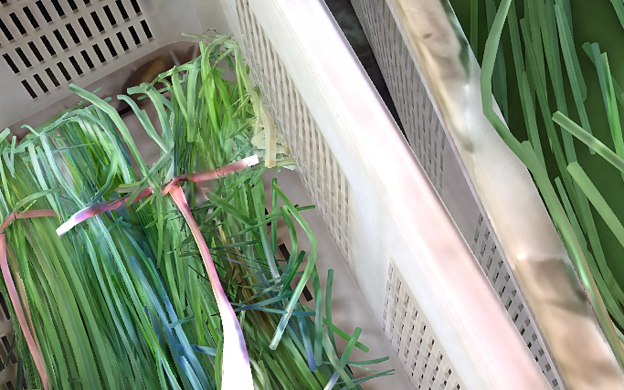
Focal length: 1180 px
From this vantage point, how far off is the spot at pixel [337, 250]?
[a] 100.1 cm [b] 53.2 cm [c] 188.2 cm [d] 353.8 cm
[a]
Can you tell me whether the spot at pixel [465, 142] or the spot at pixel [132, 113] is closer to the camera?
[a] the spot at pixel [465, 142] [b] the spot at pixel [132, 113]
[a]
What's the depth of the spot at pixel [141, 247] in this frame?
[a] 97.5 cm [b] 45.4 cm
[a]
depth of the spot at pixel [364, 130]
[a] 137.0 cm [b] 66.3 cm
[b]
Depth of the spot at pixel [432, 37] from the viewer?
[a] 16.2 cm [b] 26.0 cm [c] 66.7 cm [d] 41.6 cm
[c]
I'd like the distance from the camera to the spot at pixel [430, 273].
[a] 99.1 cm [b] 64.4 cm
[b]
